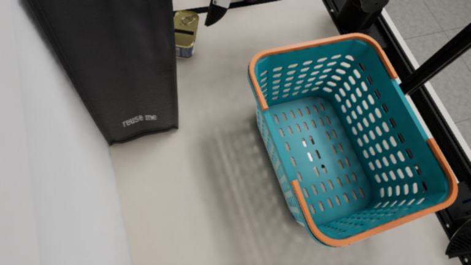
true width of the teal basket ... 10 inches
